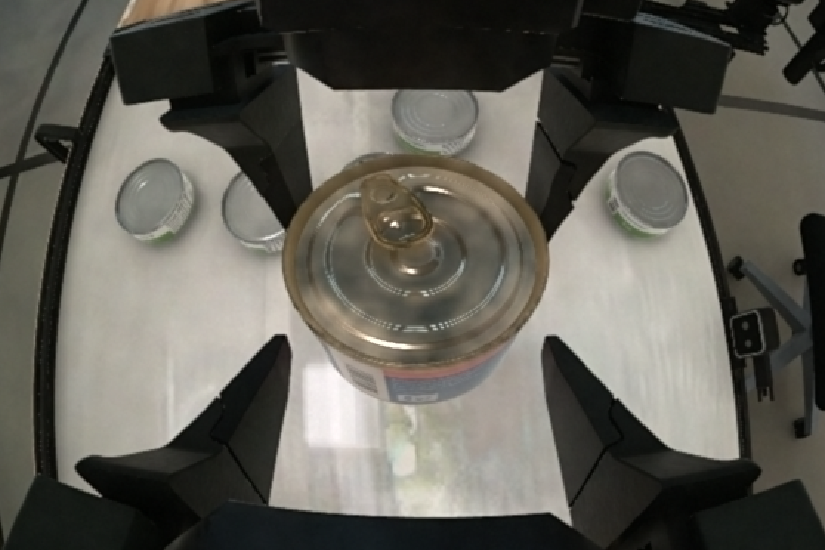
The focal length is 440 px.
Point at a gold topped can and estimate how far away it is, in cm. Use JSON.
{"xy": [416, 269], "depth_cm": 13.9}
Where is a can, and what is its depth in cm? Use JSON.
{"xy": [166, 191], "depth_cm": 38.3}
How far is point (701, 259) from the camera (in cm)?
40.3
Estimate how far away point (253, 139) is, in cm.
12.0
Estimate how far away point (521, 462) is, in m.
0.34
